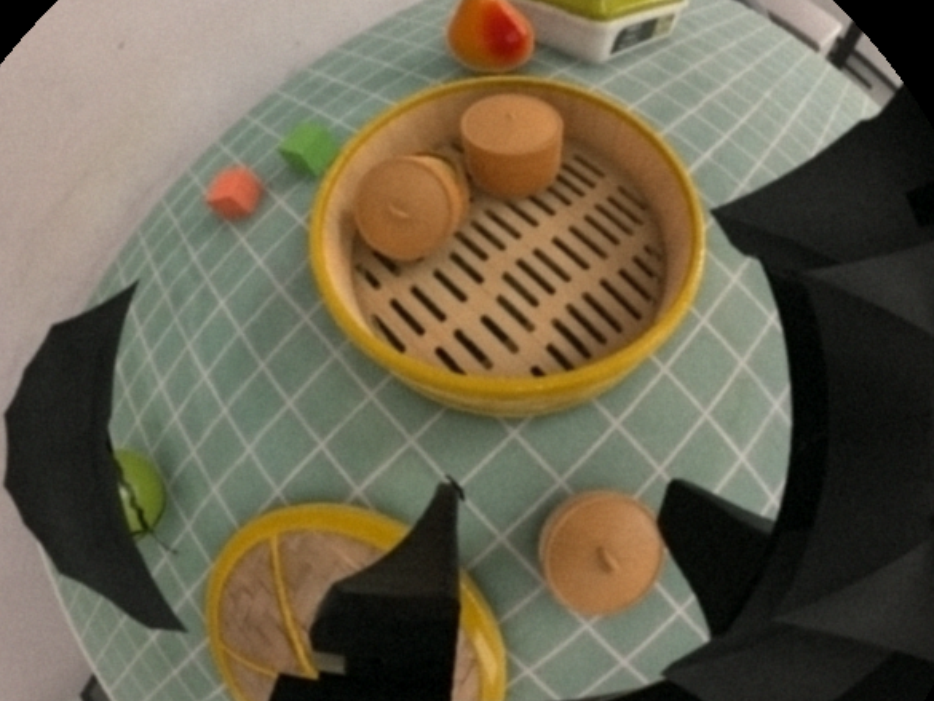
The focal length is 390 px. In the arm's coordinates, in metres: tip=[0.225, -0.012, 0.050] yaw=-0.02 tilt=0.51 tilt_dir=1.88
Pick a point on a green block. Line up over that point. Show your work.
Green block: at (305, 152)
Where the gripper would land: (547, 487)
Offset right in the image ≈ -0.176 m
Offset up in the image ≈ 0.250 m
Image right, in the arm's axes = (cos(yaw), sin(yaw)) = (cos(-0.02), sin(-0.02)) = (1.000, -0.020)
Image up, in the arm's axes = (-sin(yaw), cos(yaw)) = (0.020, 1.000)
Move = offset right · image right + offset up · image up = -0.176 · (1.000, -0.020) + 0.250 · (0.020, 1.000) = (-0.171, 0.254) m
Target = tip + move = (0.225, -0.012) + (-0.171, 0.254) = (0.054, 0.242) m
Length of the move = √((-0.171)² + 0.254²) = 0.306 m
Already lined up (within 0.02 m)? 0.306 ≥ 0.02, so no
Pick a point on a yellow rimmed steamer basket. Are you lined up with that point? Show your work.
Yellow rimmed steamer basket: at (601, 158)
Where the gripper would land: (547, 487)
Offset right in the image ≈ 0.048 m
Offset up in the image ≈ 0.220 m
Image right, in the arm's axes = (cos(yaw), sin(yaw)) = (cos(-0.02), sin(-0.02)) = (1.000, -0.020)
Image up, in the arm's axes = (-sin(yaw), cos(yaw)) = (0.020, 1.000)
Move = offset right · image right + offset up · image up = 0.048 · (1.000, -0.020) + 0.220 · (0.020, 1.000) = (0.052, 0.219) m
Target = tip + move = (0.225, -0.012) + (0.052, 0.219) = (0.277, 0.207) m
Length of the move = √(0.052² + 0.219²) = 0.225 m
Lined up (within 0.02 m)? 0.225 ≥ 0.02, so no
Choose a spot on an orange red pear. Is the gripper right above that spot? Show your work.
Orange red pear: at (502, 35)
Where the gripper would land: (547, 487)
Offset right in the image ≈ -0.012 m
Offset up in the image ≈ 0.354 m
Image right, in the arm's axes = (cos(yaw), sin(yaw)) = (cos(-0.02), sin(-0.02)) = (1.000, -0.020)
Image up, in the arm's axes = (-sin(yaw), cos(yaw)) = (0.020, 1.000)
Move = offset right · image right + offset up · image up = -0.012 · (1.000, -0.020) + 0.354 · (0.020, 1.000) = (-0.005, 0.354) m
Target = tip + move = (0.225, -0.012) + (-0.005, 0.354) = (0.220, 0.342) m
Length of the move = √((-0.005)² + 0.354²) = 0.354 m
Lined up (within 0.02 m)? 0.354 ≥ 0.02, so no
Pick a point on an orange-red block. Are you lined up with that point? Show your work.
Orange-red block: at (237, 192)
Where the gripper would land: (547, 487)
Offset right in the image ≈ -0.242 m
Offset up in the image ≈ 0.227 m
Image right, in the arm's axes = (cos(yaw), sin(yaw)) = (cos(-0.02), sin(-0.02)) = (1.000, -0.020)
Image up, in the arm's axes = (-sin(yaw), cos(yaw)) = (0.020, 1.000)
Move = offset right · image right + offset up · image up = -0.242 · (1.000, -0.020) + 0.227 · (0.020, 1.000) = (-0.237, 0.232) m
Target = tip + move = (0.225, -0.012) + (-0.237, 0.232) = (-0.012, 0.220) m
Length of the move = √((-0.237)² + 0.232²) = 0.332 m
Lined up (within 0.02 m)? 0.332 ≥ 0.02, so no
